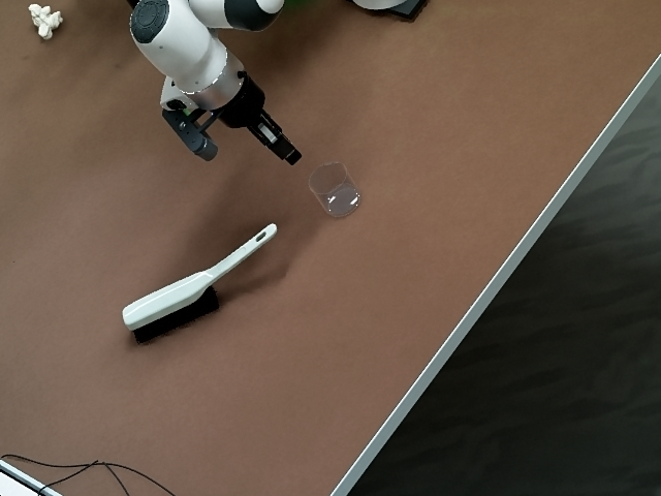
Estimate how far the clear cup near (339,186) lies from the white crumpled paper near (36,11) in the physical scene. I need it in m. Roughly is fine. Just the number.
0.8
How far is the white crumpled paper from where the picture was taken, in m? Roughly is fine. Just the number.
3.9
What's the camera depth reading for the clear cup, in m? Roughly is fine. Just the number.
3.4
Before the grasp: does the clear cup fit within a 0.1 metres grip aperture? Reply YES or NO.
YES
